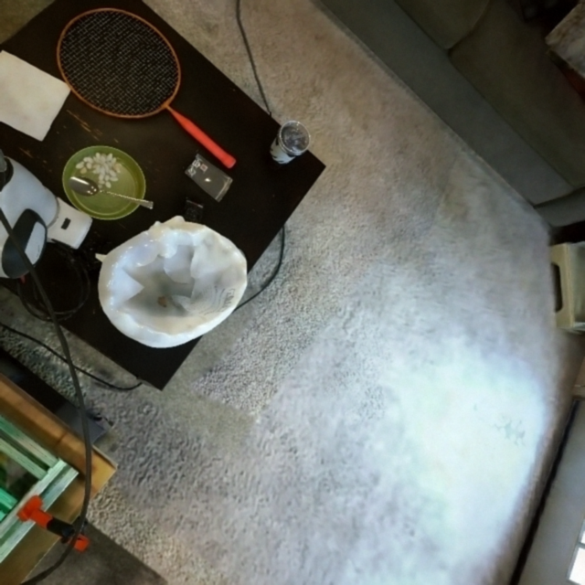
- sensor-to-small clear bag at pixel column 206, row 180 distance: 1.2 meters
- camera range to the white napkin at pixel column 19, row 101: 1.1 meters
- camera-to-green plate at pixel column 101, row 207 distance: 1.1 meters
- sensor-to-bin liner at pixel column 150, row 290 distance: 1.1 meters
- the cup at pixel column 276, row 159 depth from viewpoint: 1.3 meters
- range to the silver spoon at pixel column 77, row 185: 1.1 meters
